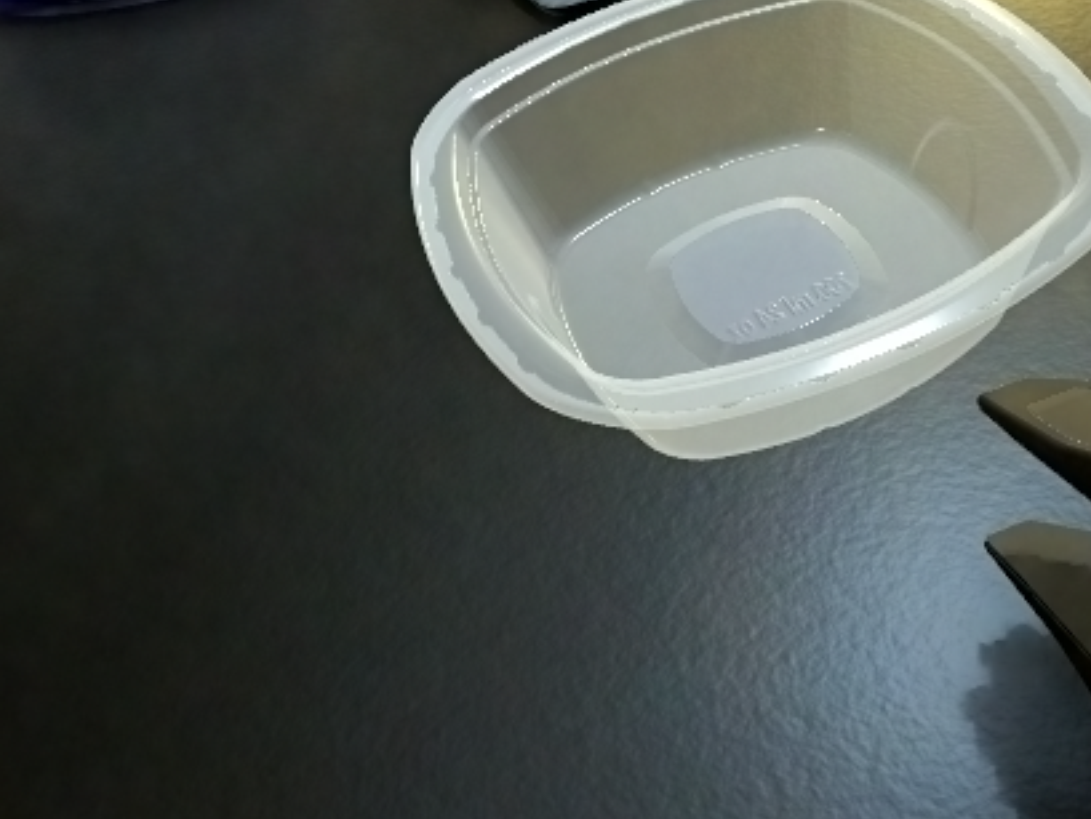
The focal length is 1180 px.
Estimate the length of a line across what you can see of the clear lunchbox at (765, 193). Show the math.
Physical size: about 17.8 cm
Edge pixels: (475, 339), (1057, 48)
Size in the image = sqrt((1057 - 475)^2 + (339 - 48)^2) = 651 px
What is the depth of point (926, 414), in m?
0.32
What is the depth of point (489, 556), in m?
0.31
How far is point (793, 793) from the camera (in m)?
0.26
